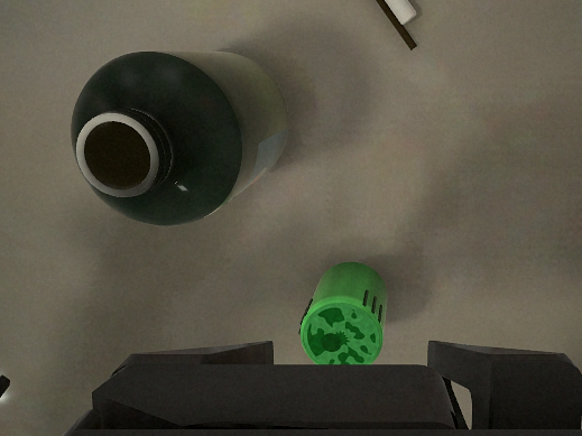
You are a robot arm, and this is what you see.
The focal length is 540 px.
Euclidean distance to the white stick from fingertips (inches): 5.8
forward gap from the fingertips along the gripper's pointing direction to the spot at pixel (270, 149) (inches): 1.6
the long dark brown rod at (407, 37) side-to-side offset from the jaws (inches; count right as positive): 1.0
